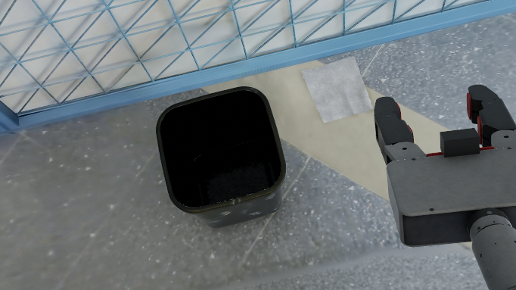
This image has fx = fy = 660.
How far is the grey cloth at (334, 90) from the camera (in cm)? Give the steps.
Actual size ≈ 11.8 cm
Endpoints: (312, 98), (363, 81)
Apparent size = sqrt((363 - 312)^2 + (98 - 81)^2) = 54 px
Distance from the camera = focal length * actual size / apparent size = 660 * 11.8 / 54 = 144.2 cm
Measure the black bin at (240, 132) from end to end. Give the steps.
Actual size ≈ 22.2 cm
Endpoints: (163, 173), (281, 144)
Apparent size = sqrt((281 - 163)^2 + (173 - 144)^2) = 122 px
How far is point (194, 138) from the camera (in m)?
1.38
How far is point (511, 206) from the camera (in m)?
0.68
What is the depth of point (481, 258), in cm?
63.1
